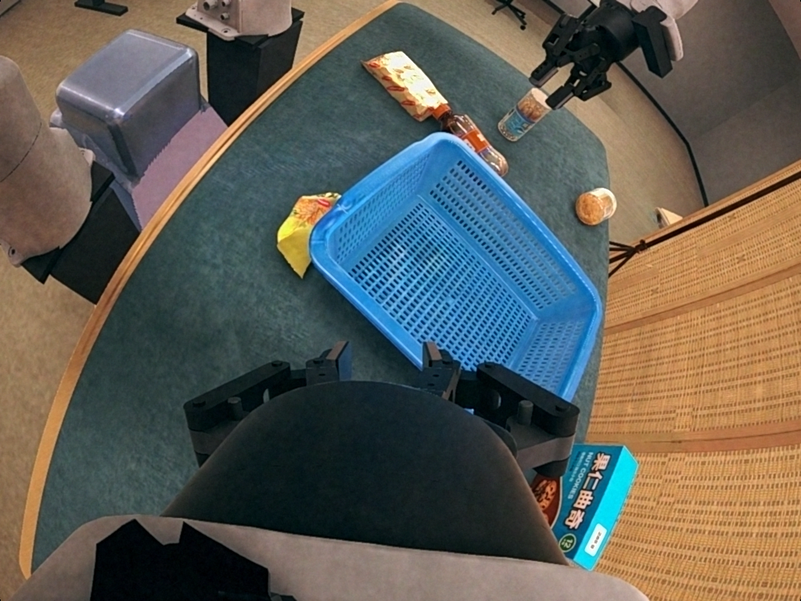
(1) What is the Euclidean distance from the gripper fingertips to the blue basket at (418, 160)? In cm, please. Tell me briefly.
Solution: Distance is 28.8 cm.
(2) I want to touch point (562, 383). How should I move, in my own frame? In cm, please. Tell me briefly.
Solution: Move the gripper 20.9 cm to the right, 9.7 cm down and 18.4 cm forward.
(3) I need the offset from my fingertips to point (356, 224) along my own left/right, up/down and forward/back axes. In cm, please. Tell me briefly.
Solution: Roughly 4.0 cm to the left, 8.9 cm up and 18.6 cm forward.
(4) fingertips—point (242, 286) distance? In cm, please. Tell me briefly.
Solution: Looks like 25.4 cm.
